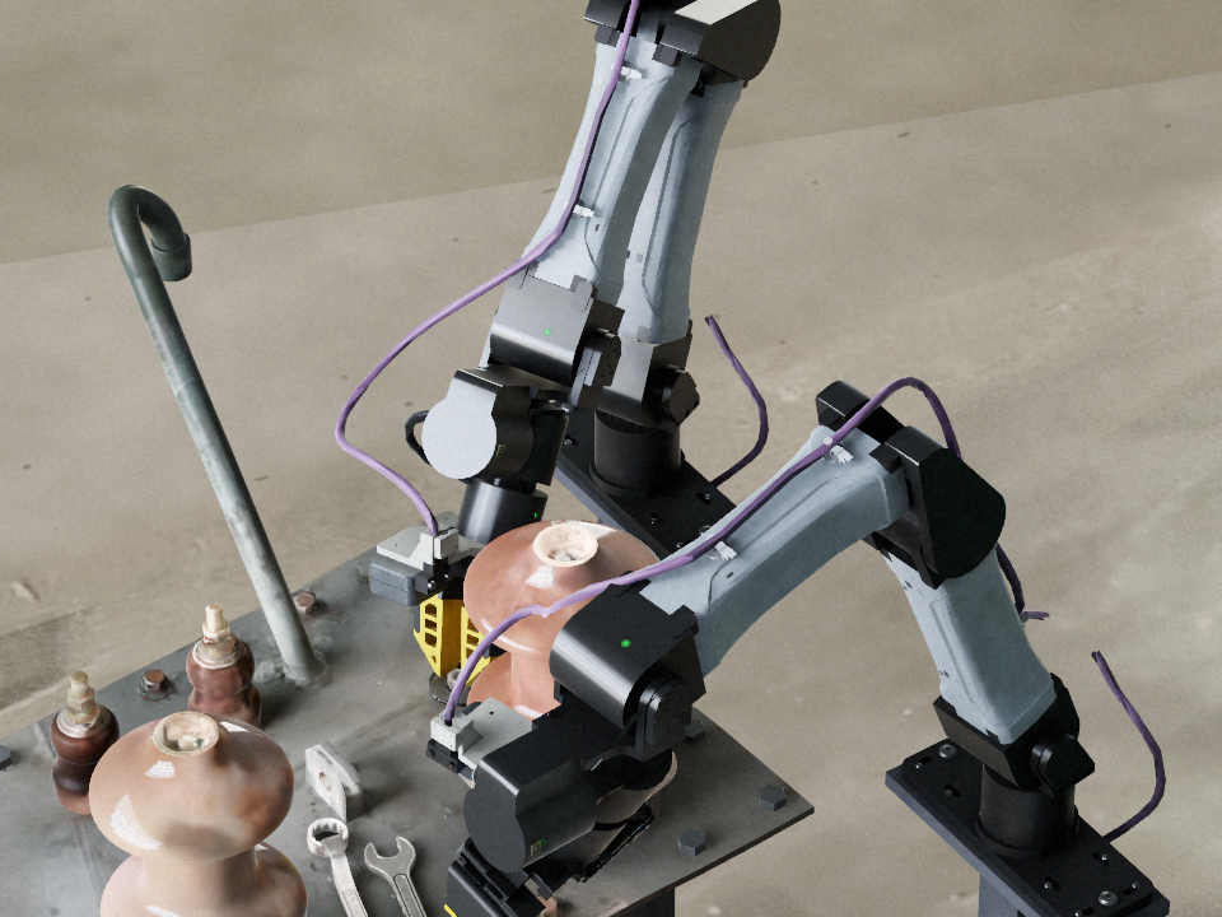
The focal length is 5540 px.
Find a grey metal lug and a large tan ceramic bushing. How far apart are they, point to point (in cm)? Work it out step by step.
Grey metal lug: at (346, 780), depth ≈ 376.2 cm
Large tan ceramic bushing: at (227, 786), depth ≈ 348.0 cm
Difference in the image plane ≈ 7.3 cm
Depth difference = 376.2 - 348.0 = 28.2 cm
Distance = sqrt(difference in the image plane^2 + depth difference^2) = sqrt(7.3^2 + 28.2^2) = 29.1 cm
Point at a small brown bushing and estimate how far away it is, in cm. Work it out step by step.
Pixel: (233, 665)
Edges: (186, 669), (254, 664)
Span in the image = sqrt((254 - 186)^2 + (669 - 664)^2) = 68 px
True span ≈ 4.7 cm
Depth = focal length * true span / span in the image = 5540 * 4.7 / 68 = 382.9 cm
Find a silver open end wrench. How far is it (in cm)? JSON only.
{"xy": [386, 865], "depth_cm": 373.7}
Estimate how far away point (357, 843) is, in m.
3.762
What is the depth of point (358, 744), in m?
3.839
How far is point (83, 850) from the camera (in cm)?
376.4
